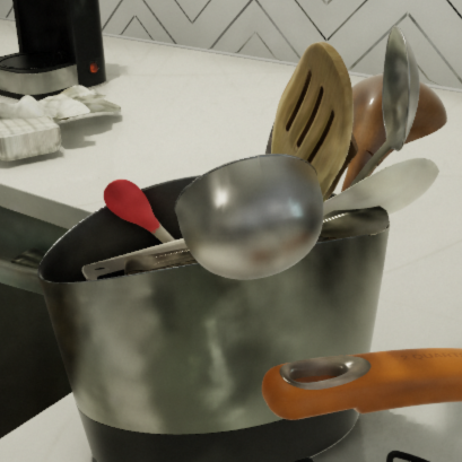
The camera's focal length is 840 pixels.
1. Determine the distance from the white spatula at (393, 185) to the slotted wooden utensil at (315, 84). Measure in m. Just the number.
0.119
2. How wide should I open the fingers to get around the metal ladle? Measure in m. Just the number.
0.064
